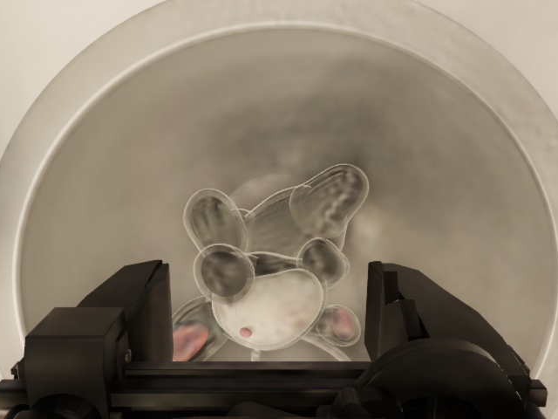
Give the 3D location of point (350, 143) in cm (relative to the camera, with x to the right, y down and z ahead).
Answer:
(2.4, -2.2, 17.3)

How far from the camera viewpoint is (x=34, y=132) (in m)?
0.122

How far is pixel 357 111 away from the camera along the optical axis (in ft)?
0.528

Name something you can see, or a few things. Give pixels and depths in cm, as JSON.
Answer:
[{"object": "plush toy", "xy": [291, 270], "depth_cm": 14.6}]

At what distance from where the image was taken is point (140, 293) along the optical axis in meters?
0.111

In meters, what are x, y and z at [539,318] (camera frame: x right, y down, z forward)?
(0.071, 0.030, 0.141)

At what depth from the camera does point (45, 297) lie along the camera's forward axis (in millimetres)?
144

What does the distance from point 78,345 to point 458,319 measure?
71 millimetres

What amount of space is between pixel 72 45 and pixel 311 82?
0.068m

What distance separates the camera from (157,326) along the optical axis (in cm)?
11.5

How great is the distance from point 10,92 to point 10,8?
0.019 m

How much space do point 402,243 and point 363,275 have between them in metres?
0.020

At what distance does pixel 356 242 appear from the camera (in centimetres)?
19.0

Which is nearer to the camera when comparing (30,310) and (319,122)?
(30,310)

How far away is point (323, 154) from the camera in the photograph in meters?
0.179

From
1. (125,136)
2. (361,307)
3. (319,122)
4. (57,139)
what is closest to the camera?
(57,139)

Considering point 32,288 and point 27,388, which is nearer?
point 27,388

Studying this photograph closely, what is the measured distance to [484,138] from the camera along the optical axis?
0.135m
